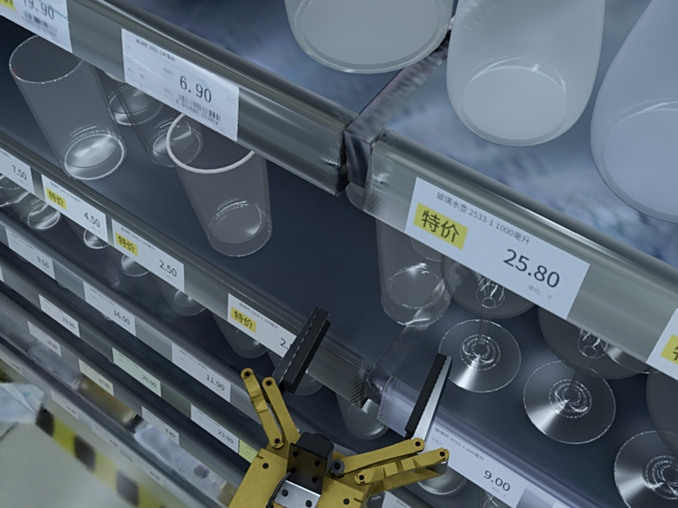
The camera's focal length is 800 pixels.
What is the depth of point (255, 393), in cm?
59.9
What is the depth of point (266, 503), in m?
0.55
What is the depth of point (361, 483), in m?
0.56
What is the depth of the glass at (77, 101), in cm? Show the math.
Actual size ≈ 6.9 cm
Edges: (37, 123), (103, 88)
Apparent size = √((103 − 37)² + (123 − 88)²) = 75 px
Depth = focal length × actual size ÷ apparent size = 800 × 6.9 ÷ 75 = 73.6 cm
